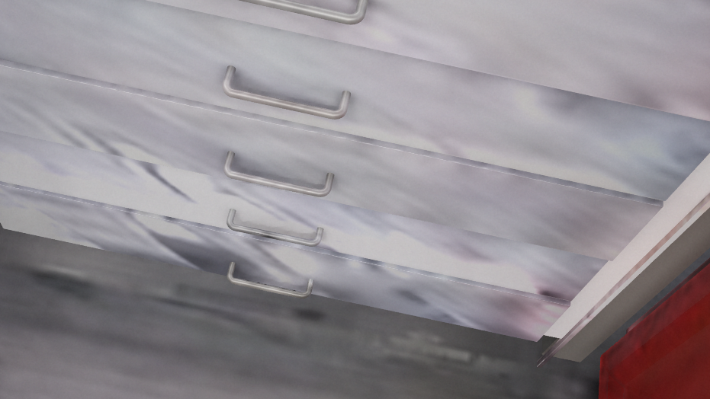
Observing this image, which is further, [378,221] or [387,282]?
[387,282]

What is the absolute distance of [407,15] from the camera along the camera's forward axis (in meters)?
0.669

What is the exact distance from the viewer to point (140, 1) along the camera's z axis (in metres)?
0.725

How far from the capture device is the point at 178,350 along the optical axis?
1261 millimetres

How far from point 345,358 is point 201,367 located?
211mm

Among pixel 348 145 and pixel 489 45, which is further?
pixel 348 145

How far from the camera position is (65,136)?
0.939m

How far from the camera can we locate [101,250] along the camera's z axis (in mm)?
1320

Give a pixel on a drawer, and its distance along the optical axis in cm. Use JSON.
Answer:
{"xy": [397, 286], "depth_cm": 113.2}

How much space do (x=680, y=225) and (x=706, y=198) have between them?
0.056 metres

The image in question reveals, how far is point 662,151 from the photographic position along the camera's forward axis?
0.779 metres

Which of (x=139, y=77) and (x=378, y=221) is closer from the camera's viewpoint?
(x=139, y=77)

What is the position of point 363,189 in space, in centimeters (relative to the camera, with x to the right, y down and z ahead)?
(0.9, -1.0, 92.6)

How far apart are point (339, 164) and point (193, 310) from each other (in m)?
0.505

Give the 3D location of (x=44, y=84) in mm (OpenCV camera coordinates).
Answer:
(-308, -115, 855)

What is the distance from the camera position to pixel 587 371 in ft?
4.335

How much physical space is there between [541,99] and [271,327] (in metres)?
0.678

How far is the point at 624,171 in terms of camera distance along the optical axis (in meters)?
0.818
